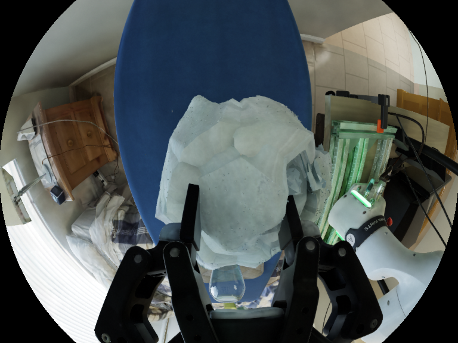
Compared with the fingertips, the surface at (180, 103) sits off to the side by 0.077 m left.
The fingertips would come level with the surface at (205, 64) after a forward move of 0.169 m.
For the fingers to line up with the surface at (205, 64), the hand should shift 0.039 m left.
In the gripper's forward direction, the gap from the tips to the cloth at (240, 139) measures 0.006 m.
